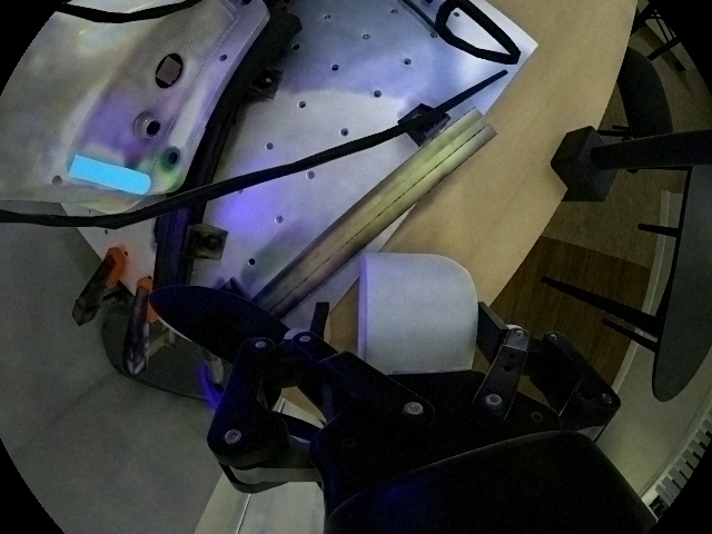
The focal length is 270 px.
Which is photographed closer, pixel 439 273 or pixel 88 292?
pixel 439 273

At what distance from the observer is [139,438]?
42.8 cm

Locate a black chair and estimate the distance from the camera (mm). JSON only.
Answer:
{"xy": [633, 131], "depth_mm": 568}

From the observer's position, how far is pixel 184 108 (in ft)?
0.455

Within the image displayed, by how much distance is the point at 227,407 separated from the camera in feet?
0.226

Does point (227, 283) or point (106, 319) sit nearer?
point (227, 283)

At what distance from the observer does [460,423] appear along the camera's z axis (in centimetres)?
6.9

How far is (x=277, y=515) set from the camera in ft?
2.062

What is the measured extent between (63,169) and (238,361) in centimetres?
13.6

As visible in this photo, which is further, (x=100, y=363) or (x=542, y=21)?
(x=100, y=363)

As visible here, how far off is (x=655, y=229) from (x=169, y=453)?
2412 millimetres

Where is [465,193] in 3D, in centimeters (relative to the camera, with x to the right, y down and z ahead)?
(8.7, -5.9, 19.9)

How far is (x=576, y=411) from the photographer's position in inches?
2.51

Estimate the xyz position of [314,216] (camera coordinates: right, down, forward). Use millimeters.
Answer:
(-30, -37, 195)

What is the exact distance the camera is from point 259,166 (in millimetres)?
187

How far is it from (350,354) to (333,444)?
0.114 feet

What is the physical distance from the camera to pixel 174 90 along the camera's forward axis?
0.403ft

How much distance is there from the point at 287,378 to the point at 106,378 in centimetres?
96.2
